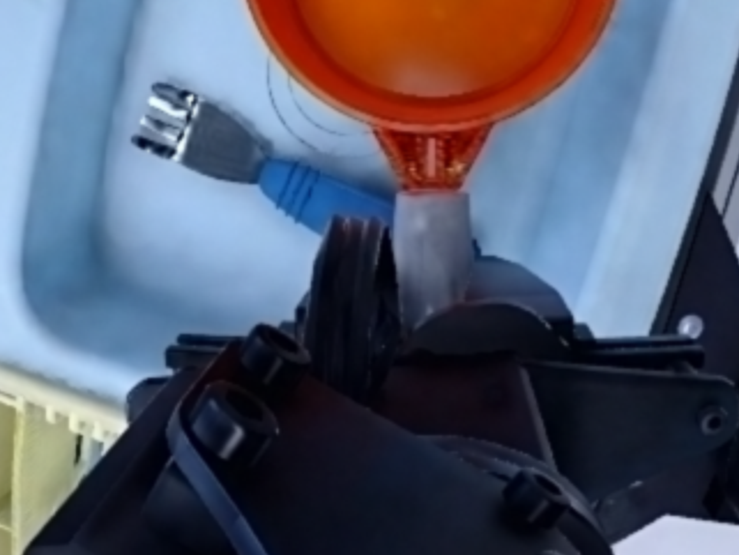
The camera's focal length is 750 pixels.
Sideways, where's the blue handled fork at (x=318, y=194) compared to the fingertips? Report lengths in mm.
Approximately 39mm to the left.
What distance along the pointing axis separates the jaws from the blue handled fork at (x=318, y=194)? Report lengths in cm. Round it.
That'd be 7cm.
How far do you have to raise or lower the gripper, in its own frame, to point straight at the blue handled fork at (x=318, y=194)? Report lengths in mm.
Go 16mm up.
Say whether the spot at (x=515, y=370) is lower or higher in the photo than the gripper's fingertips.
The spot at (x=515, y=370) is lower in the photo.
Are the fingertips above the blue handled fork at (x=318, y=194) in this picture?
No.
